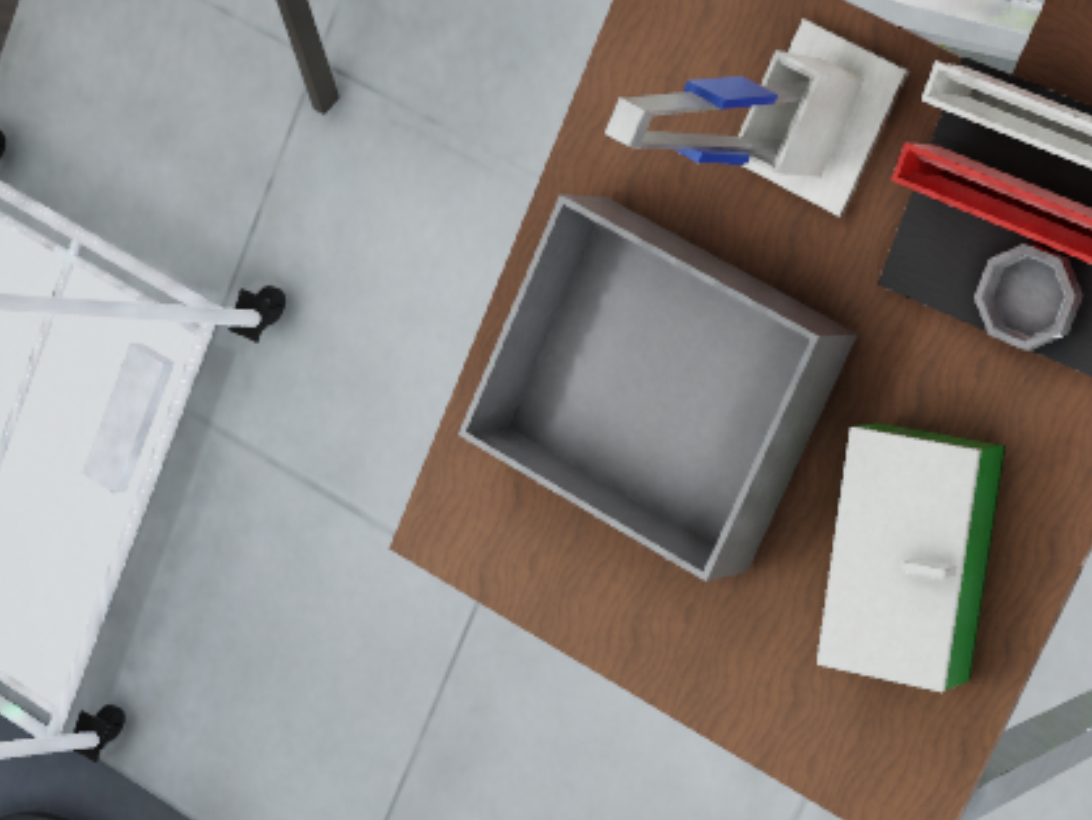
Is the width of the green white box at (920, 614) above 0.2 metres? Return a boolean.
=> False
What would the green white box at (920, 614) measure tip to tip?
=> It comes to about 0.14 metres.
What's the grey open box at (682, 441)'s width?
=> It measures about 0.19 metres.
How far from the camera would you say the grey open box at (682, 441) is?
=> It's 1.63 metres away.
